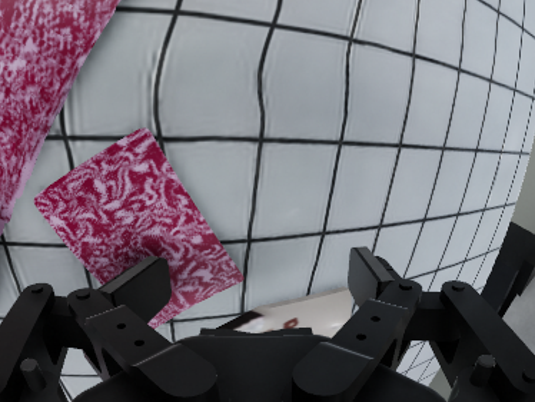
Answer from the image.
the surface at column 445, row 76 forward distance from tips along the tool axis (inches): 0.8
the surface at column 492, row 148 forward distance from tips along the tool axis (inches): 2.0
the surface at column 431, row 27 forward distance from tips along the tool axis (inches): 0.4
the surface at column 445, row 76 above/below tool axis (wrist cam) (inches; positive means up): 3.7
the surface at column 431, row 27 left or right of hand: right
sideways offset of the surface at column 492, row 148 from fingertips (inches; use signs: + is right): 6.7
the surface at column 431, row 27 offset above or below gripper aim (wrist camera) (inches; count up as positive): 4.6
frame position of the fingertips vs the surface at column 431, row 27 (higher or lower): lower
